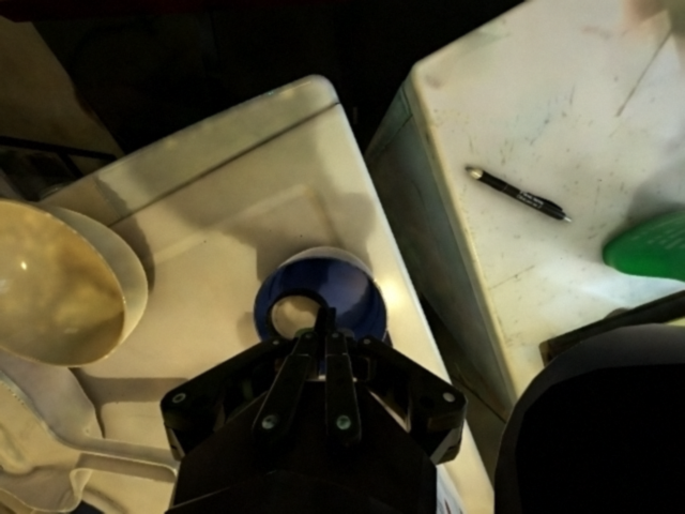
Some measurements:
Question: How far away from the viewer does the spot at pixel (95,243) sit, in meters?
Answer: 0.160 m.

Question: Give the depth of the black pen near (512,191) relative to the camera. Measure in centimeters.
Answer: 25.4 cm.

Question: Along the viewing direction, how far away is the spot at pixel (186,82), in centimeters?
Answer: 105.1 cm.

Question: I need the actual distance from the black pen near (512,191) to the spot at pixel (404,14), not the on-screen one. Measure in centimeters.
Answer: 120.8 cm.

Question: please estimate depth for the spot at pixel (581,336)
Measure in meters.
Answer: 0.322 m.

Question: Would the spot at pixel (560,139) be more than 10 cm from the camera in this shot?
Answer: Yes.

